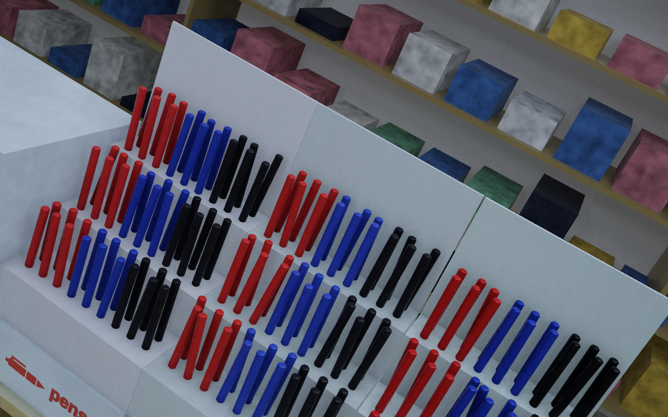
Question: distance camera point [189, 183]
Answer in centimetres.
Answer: Maybe 85.6 cm.

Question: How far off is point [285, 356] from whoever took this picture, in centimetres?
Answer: Looks like 75.7 cm.

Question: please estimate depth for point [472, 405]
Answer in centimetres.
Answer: That's 70.9 cm.

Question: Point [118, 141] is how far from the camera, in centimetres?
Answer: Its depth is about 87.9 cm.

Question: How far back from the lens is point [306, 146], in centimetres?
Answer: It's 81.2 cm away.

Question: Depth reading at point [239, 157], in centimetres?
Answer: About 83.3 cm.

